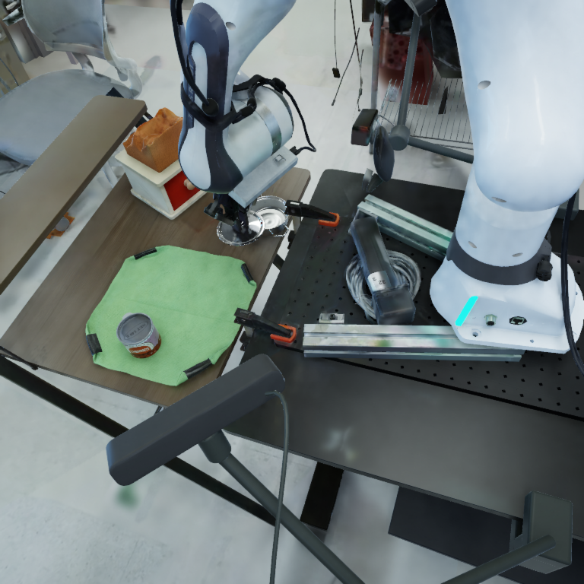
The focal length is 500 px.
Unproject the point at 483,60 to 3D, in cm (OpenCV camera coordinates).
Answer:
(17.1, -20.7, 44.9)

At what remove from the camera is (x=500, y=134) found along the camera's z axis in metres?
0.450

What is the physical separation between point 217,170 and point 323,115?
76.08 inches

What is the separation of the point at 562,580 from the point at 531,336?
756 millimetres

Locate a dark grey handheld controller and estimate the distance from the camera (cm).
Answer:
(396,303), 77.7 cm

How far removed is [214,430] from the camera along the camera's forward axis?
464mm

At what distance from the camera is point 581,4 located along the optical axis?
0.418 m

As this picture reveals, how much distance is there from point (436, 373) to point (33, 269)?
1.793 metres

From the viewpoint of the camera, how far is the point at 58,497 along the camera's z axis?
1.489 metres

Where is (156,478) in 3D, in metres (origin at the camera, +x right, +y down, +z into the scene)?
(-0.406, 0.558, 1.498)

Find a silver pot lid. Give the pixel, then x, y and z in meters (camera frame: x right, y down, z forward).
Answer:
(234, 238), at (-0.114, -0.107, 0.998)

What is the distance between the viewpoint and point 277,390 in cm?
47.8

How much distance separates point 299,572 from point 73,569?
0.620m

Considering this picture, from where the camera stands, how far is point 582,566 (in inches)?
45.01

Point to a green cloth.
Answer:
(192, 338)

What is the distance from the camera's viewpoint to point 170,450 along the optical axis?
0.452 metres

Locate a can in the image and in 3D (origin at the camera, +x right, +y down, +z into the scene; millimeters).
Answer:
[140, 350], at (-271, 104, 895)

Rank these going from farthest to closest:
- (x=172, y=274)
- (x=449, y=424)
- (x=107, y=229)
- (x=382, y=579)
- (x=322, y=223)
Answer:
(x=382, y=579) > (x=107, y=229) > (x=172, y=274) > (x=322, y=223) > (x=449, y=424)

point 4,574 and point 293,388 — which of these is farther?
point 4,574

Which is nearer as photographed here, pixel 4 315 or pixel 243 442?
pixel 243 442

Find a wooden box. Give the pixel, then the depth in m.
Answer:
(176, 198), 1.111 m

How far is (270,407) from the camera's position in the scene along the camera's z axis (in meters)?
0.775
